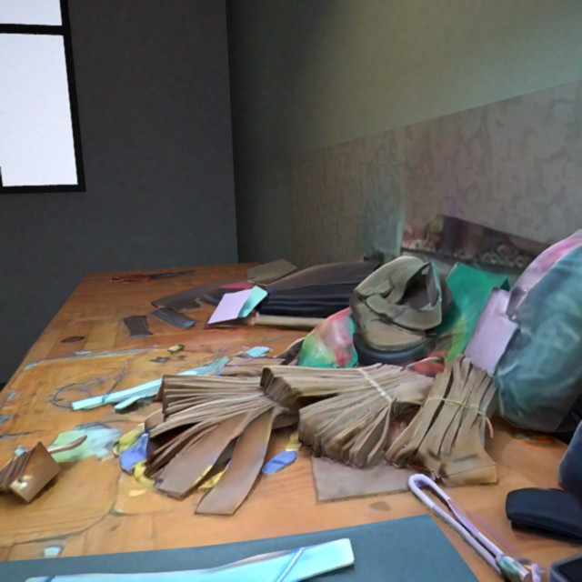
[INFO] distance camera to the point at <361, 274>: 1110 mm.
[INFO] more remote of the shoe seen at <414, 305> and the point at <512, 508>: The shoe seen at <414, 305>.
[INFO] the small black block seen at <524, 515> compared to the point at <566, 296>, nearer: The small black block seen at <524, 515>.
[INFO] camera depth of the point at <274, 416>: 534 mm.
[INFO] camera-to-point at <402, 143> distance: 1082 mm.
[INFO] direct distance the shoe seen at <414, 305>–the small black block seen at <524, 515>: 356 mm.
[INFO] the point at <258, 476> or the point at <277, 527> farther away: The point at <258, 476>.
